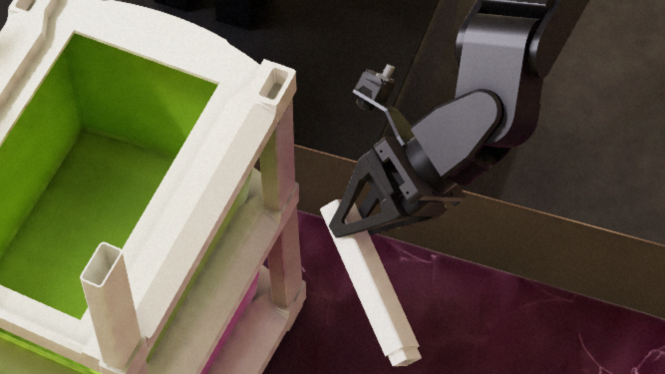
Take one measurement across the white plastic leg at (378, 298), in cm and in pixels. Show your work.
Actual size ≈ 16.6 cm
Edges: (334, 200), (408, 364)
Size in the image = √((408 - 334)² + (364 - 200)²) = 180 px
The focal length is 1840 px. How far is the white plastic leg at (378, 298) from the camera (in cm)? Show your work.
Distance from the camera = focal length × actual size / size in the image = 1840 × 16.6 / 180 = 169.7 cm
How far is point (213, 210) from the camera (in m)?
1.653
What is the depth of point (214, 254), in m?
1.834
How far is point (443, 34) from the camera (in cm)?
274.3
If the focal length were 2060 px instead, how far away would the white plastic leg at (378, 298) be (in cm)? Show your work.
Distance from the camera = focal length × actual size / size in the image = 2060 × 16.6 / 180 = 190.0 cm
